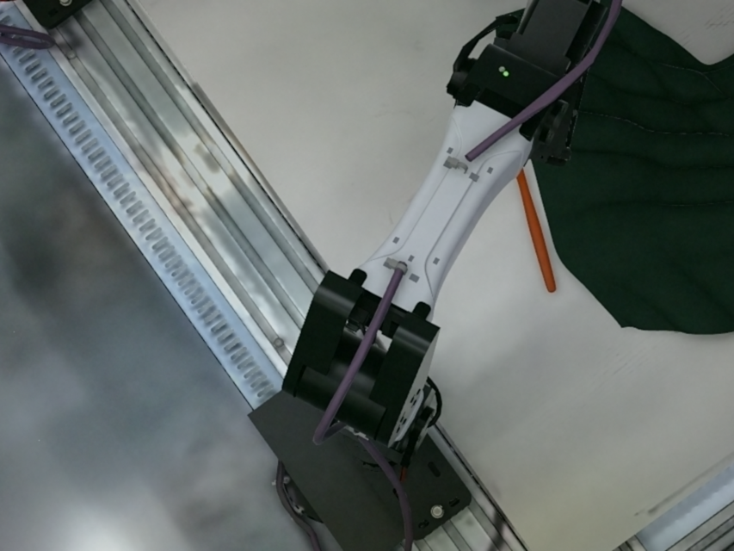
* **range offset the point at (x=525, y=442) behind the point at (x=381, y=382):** 42 centimetres
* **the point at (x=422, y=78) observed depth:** 188 centimetres
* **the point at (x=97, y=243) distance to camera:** 188 centimetres
